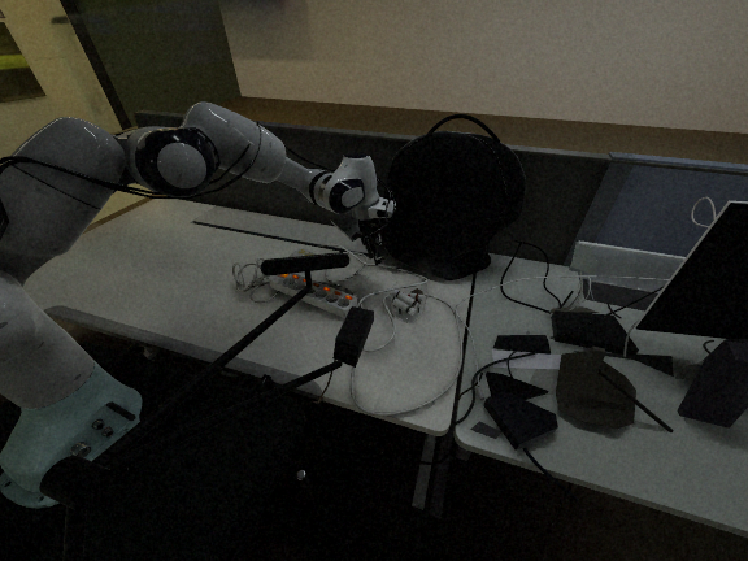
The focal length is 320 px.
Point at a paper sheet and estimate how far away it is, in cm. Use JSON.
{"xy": [553, 360], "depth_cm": 85.8}
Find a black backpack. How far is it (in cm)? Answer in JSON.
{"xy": [444, 170], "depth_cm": 94.2}
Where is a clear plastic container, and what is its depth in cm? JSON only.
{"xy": [408, 314], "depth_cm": 94.3}
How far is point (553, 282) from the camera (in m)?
1.12
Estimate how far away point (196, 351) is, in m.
0.88
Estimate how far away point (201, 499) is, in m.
0.58
